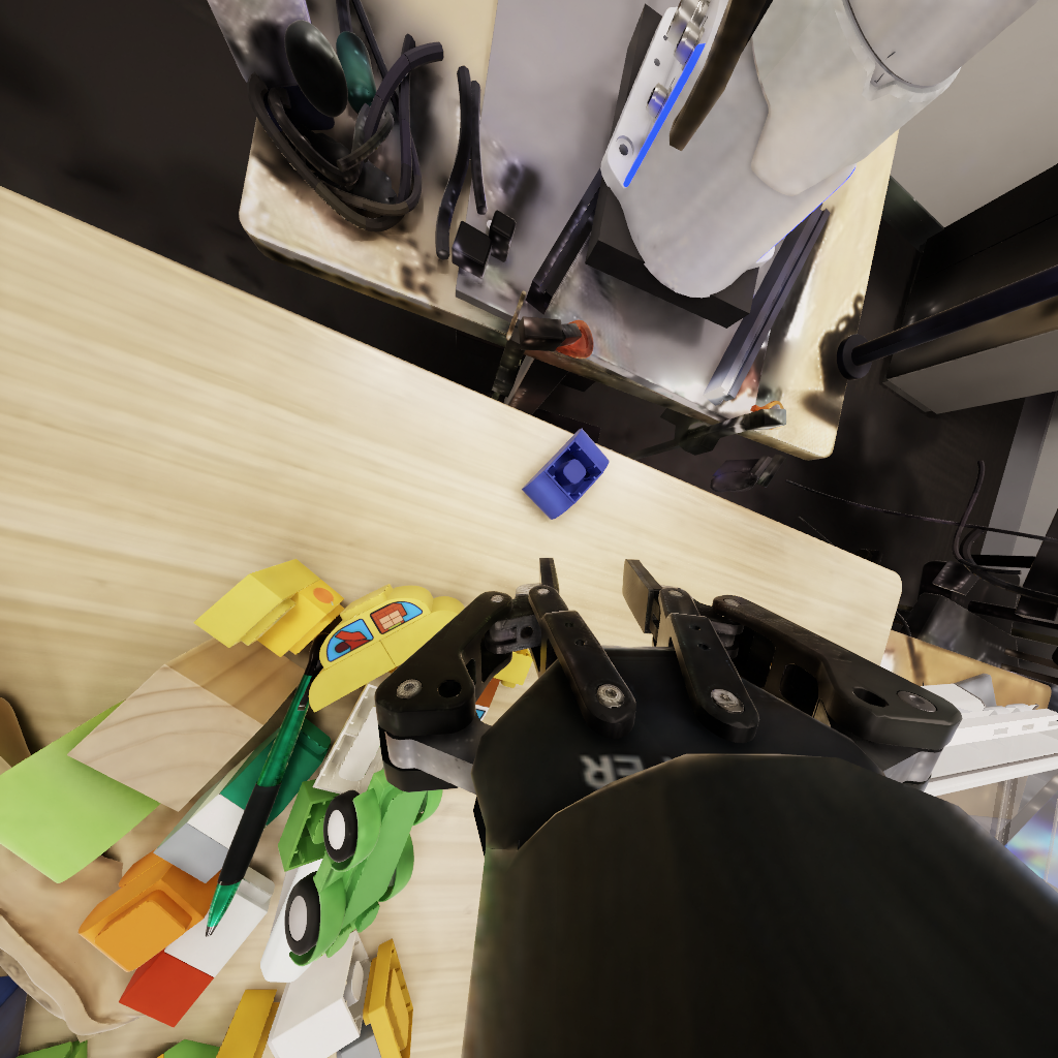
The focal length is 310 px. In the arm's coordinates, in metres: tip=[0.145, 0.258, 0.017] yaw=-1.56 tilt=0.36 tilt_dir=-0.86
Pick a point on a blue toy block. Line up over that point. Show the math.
Blue toy block: at (561, 471)
Where the gripper would land: (548, 556)
Gap right in the image ≈ 0.003 m
Gap up in the image ≈ 0.062 m
Image right, in the arm's axes = (cos(yaw), sin(yaw)) = (cos(-1.56), sin(-1.56)) = (0.011, -1.000)
Image up, in the arm's axes = (-sin(yaw), cos(yaw)) = (1.000, 0.011)
Move = gap right · image right + gap up · image up = 0.003 · (0.011, -1.000) + 0.062 · (1.000, 0.011) = (0.062, -0.002) m
New position = tip + move = (0.145, 0.258) + (0.062, -0.002) = (0.207, 0.256) m
Distance to move = √(0.062² + (-0.002)²) = 0.062 m
Lined up already (within 0.02 m)? 0.062 ≥ 0.02, so no
